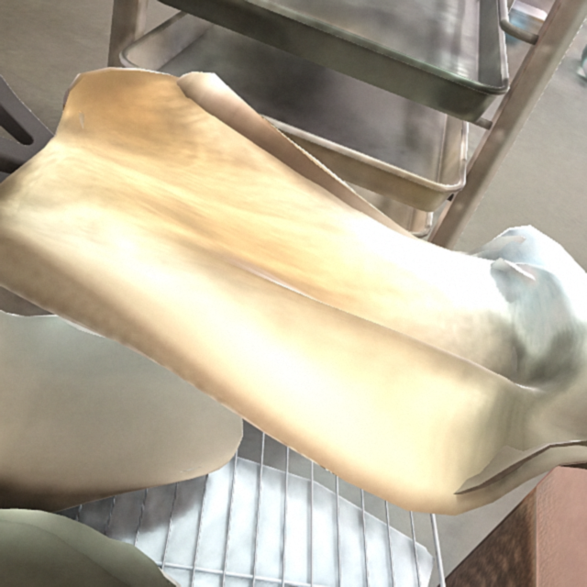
<question>Could you tell me how far apart the wire rack at pixel (223, 572) and the metal tray trolley at pixel (537, 58) really are in mm?</question>
<answer>Close to 556 mm.</answer>
<question>From this vantage point, how far off is the metal tray trolley at pixel (537, 58) in mm?</question>
<answer>Looks like 621 mm.</answer>
<question>How far away from the viewer does the wire rack at pixel (223, 572) sit in mm?</question>
<answer>The wire rack at pixel (223, 572) sits about 507 mm away.</answer>
<question>Tell me if the point at (315, 89) is farther away than the point at (158, 328). Yes or no?</question>
<answer>Yes.</answer>
<question>please estimate depth for the oven mitt at pixel (379, 367)
I need it in mm.</question>
<answer>I'd say 229 mm.</answer>
